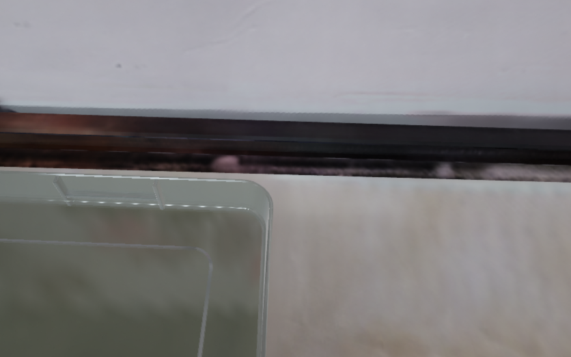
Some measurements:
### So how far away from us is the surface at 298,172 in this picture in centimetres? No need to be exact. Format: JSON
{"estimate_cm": 17}

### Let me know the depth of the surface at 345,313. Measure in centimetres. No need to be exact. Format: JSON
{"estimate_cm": 13}

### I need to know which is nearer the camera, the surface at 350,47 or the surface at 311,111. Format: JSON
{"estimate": "surface at 350,47"}

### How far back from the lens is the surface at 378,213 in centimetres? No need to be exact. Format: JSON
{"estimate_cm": 15}

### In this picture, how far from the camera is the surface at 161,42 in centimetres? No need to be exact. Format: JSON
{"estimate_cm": 17}

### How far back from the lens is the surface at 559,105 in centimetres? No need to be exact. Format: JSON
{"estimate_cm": 22}

